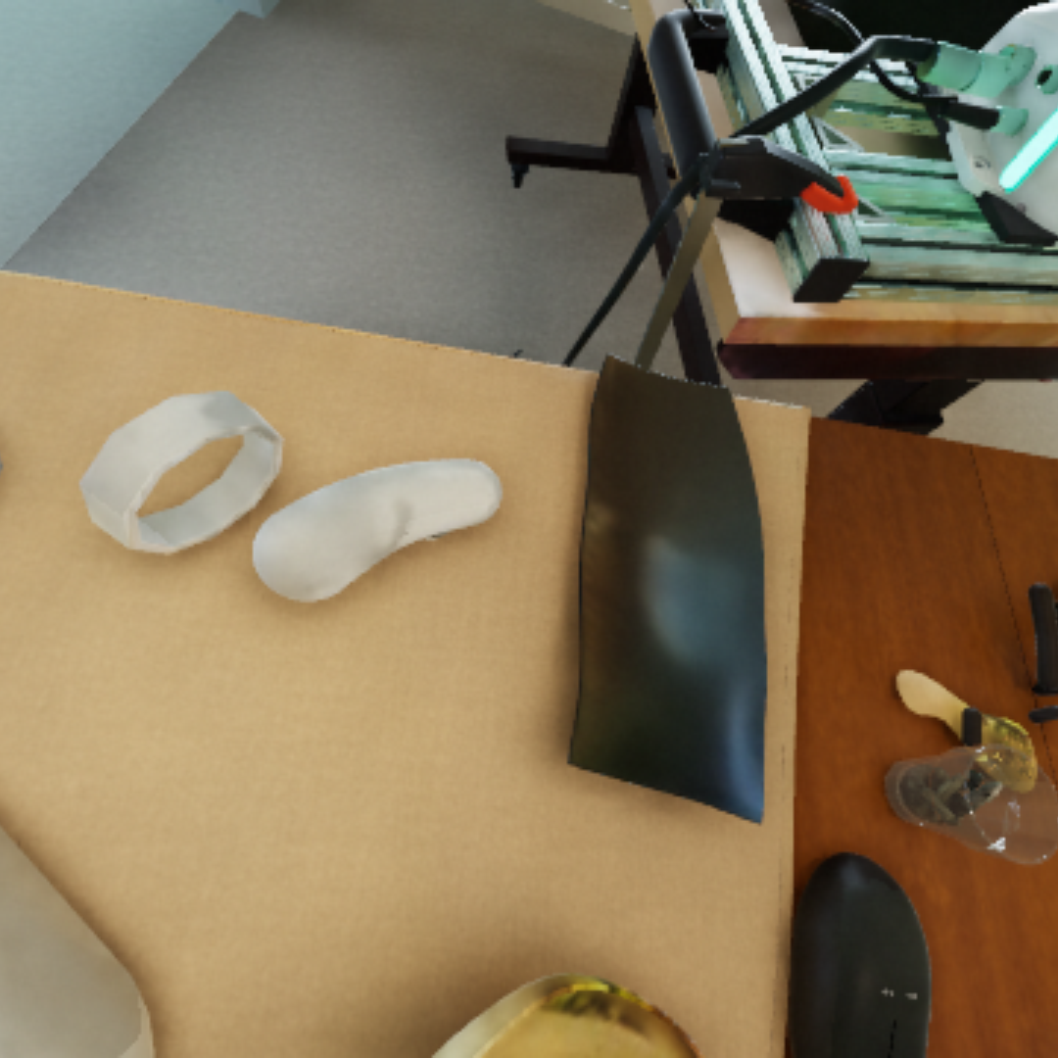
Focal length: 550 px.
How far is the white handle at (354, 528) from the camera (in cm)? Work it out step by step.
Real span ~ 12.4 cm
Edges: (258, 574), (484, 466)
Span in pixels = sqrt((484 - 258)**2 + (574 - 466)**2) = 250 px
Distance = focal length * real span / span in pixels = 550 * 12.4 / 250 = 27.3 cm
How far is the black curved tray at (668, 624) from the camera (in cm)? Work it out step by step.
Real span ~ 11.2 cm
Edges: (579, 583), (763, 593)
Span in pixels = sqrt((763 - 579)**2 + (593 - 583)**2) = 184 px
Distance = focal length * real span / span in pixels = 550 * 11.2 / 184 = 33.5 cm
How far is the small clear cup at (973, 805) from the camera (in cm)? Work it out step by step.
Real span ~ 5.1 cm
Edges: (961, 843), (994, 743)
Span in pixels = sqrt((994 - 961)**2 + (843 - 743)**2) = 105 px
Distance = focal length * real span / span in pixels = 550 * 5.1 / 105 = 26.7 cm
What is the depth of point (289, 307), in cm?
126.8
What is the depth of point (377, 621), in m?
0.30
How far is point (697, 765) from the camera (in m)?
0.27
